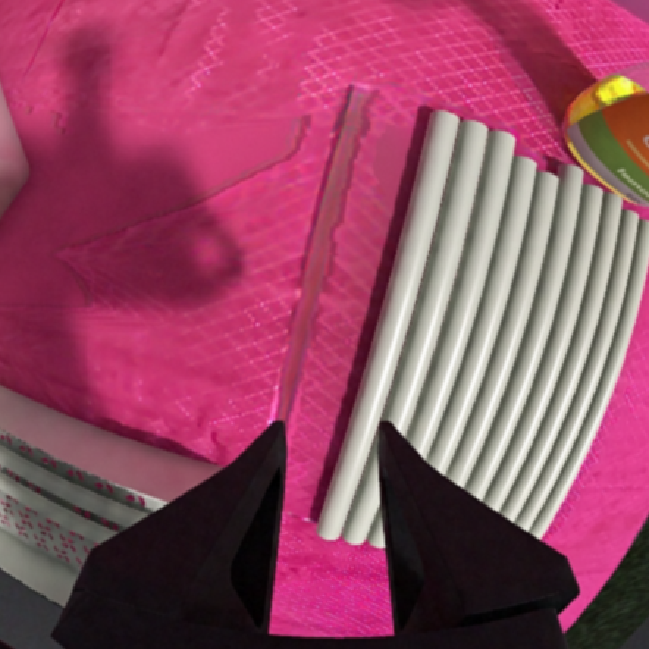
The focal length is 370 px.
- How far is the white plastic tube at 438,135 from where the picture was taken?
- 17.9 centimetres
- what's the real distance the point at 477,193 to the white plastic tube at 438,135
- 4.0 centimetres
- What distance is the point at 477,193 from the camera at?
- 18.9 centimetres
- Quick sanity check: the point at 516,240 more than 38 centimetres out from the camera?
- no
- depth of the point at 483,445
- 21.5 centimetres
- delta depth the point at 9,184 vs the point at 643,128?
- 8.0 centimetres
- Range to the point at 564,428?
- 20.8 centimetres
- depth of the point at 407,225
- 19.2 centimetres
